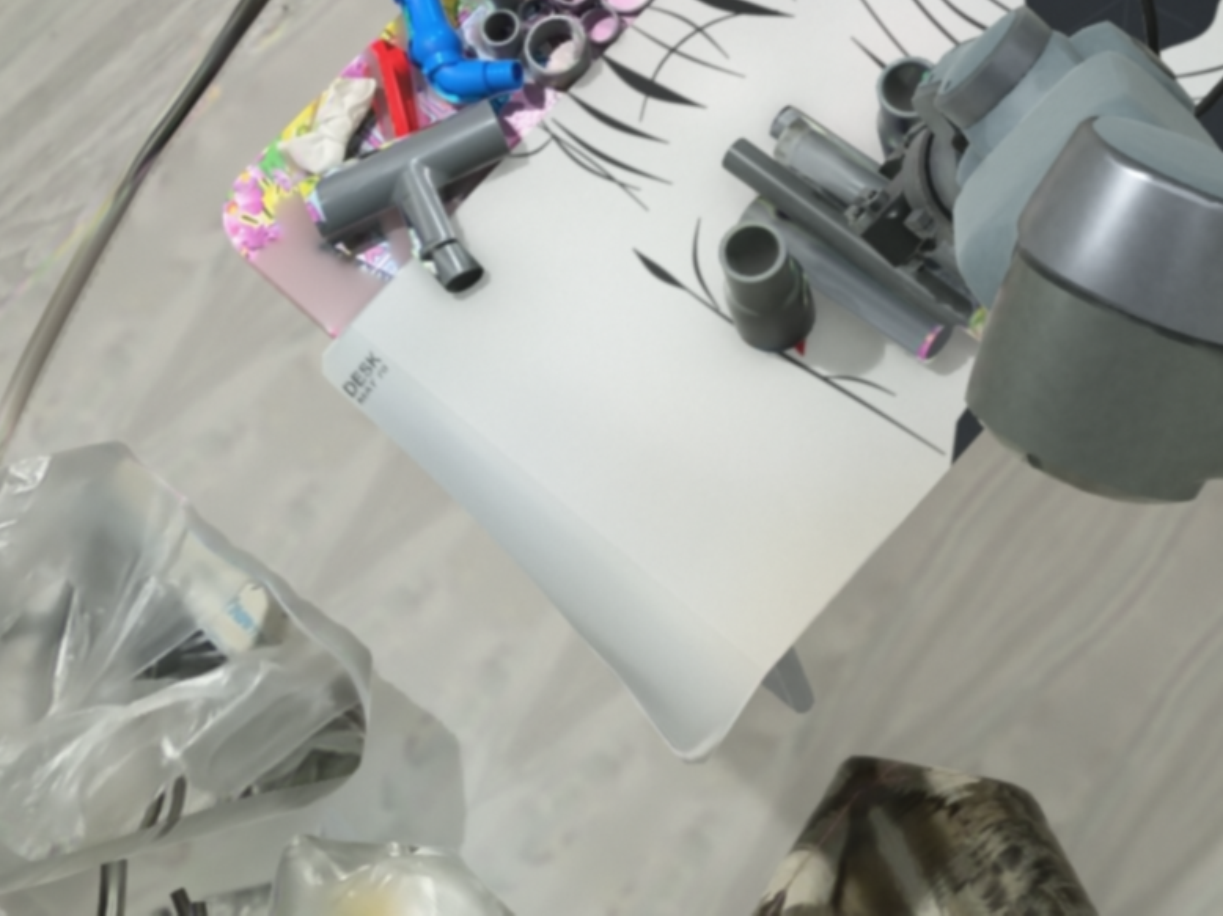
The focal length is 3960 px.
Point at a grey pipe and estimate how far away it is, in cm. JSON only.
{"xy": [766, 178], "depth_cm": 202.7}
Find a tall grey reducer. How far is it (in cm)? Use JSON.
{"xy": [758, 304], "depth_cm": 198.5}
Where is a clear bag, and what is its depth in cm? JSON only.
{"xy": [13, 637], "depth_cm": 226.5}
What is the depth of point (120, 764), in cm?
221.1
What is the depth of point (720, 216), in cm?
206.7
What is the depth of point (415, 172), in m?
2.08
